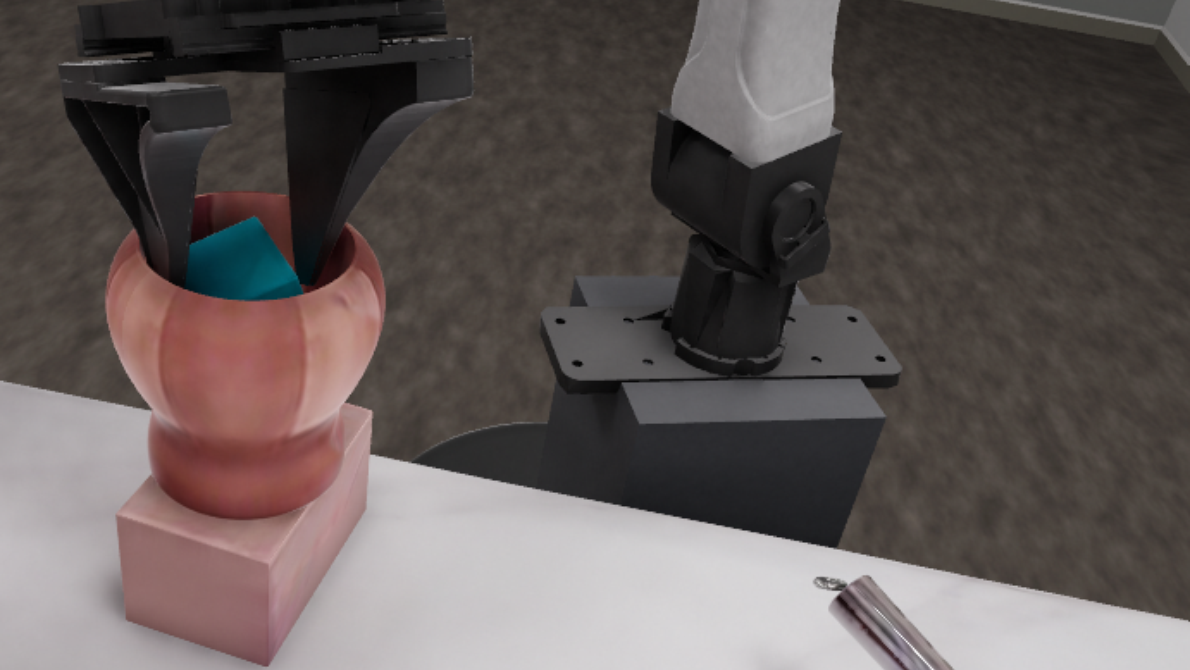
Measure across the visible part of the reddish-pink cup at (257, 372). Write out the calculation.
Actual span ≈ 8.0 cm
Edges: (129, 376), (365, 369)
Span in the image = √((365 − 129)² + (376 − 369)²) = 236 px
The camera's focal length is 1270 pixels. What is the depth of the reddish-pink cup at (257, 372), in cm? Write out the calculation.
Distance = focal length × actual span / span in the image = 1270 × 8.0 / 236 = 43.1 cm
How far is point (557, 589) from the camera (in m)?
0.543
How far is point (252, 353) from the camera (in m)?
0.414
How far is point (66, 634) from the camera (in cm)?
48.9
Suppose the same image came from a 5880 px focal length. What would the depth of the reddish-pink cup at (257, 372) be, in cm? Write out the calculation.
Distance = focal length × actual span / span in the image = 5880 × 8.0 / 236 = 199.3 cm
